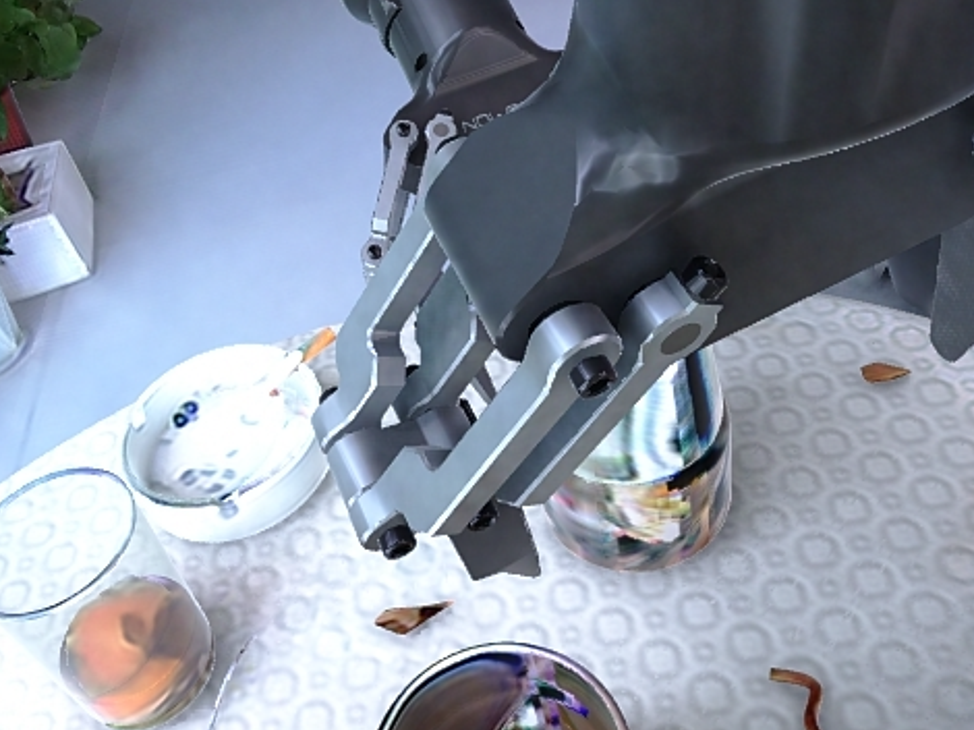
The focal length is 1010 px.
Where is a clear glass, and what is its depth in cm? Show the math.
Position in the image: (127, 641)
Edge pixels: (4, 499), (198, 694)
Apparent size = √((198 − 4)² + (694 − 499)²) = 275 px
Actual size ≈ 9.9 cm
Distance = focal length × actual size ÷ apparent size = 1010 × 9.9 ÷ 275 = 36.4 cm
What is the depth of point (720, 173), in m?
0.107
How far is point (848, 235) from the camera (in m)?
0.136
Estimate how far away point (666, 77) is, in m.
0.100
